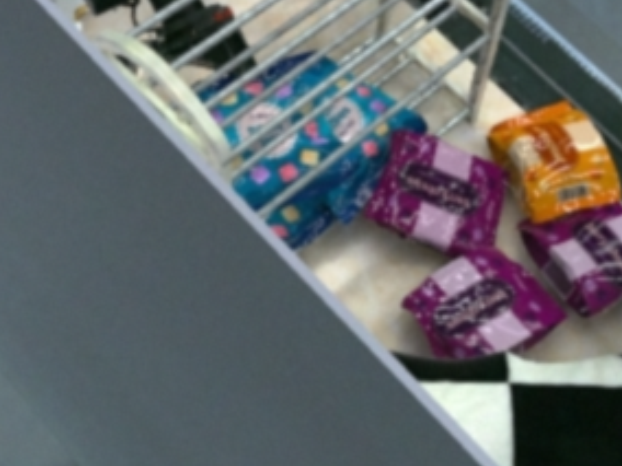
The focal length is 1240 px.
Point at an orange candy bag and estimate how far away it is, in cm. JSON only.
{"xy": [563, 167], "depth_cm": 158.6}
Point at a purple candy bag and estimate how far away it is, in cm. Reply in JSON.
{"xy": [491, 283], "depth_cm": 150.7}
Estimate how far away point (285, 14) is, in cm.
174.9
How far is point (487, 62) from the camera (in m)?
1.57
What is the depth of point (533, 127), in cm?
164.2
